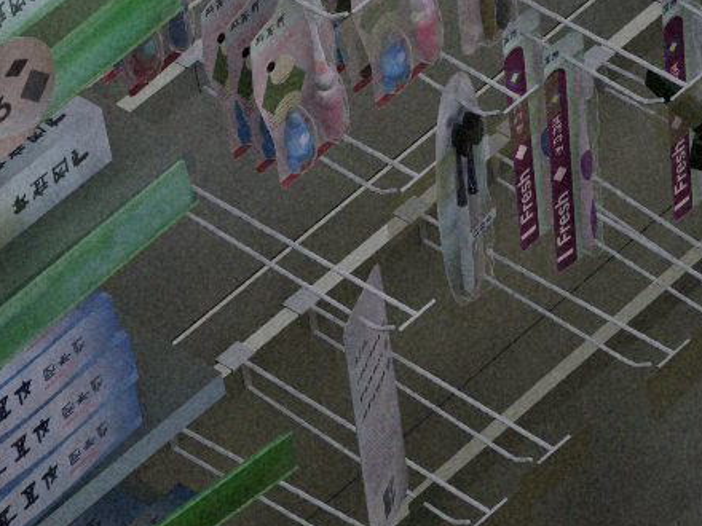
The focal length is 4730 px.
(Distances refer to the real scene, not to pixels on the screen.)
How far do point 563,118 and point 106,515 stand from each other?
1.540ft

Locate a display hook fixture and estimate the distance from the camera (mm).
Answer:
(382, 32), 3192 mm

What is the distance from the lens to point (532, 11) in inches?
143.39

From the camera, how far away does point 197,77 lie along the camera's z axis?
3.621 metres

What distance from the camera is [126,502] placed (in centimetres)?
366.2

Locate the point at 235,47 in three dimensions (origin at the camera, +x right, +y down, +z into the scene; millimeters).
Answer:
(-80, -150, 3276)

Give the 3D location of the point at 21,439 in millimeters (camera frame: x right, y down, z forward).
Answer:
(-237, 127, 3397)

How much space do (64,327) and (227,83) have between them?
0.715 feet

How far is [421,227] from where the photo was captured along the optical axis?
3933mm

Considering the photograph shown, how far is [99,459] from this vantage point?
11.423ft

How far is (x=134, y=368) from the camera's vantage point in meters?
3.469

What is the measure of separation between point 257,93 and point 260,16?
0.053 meters

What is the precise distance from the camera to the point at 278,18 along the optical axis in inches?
128.16

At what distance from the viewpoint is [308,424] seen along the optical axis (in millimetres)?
3808

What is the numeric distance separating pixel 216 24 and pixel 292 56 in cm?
5.8
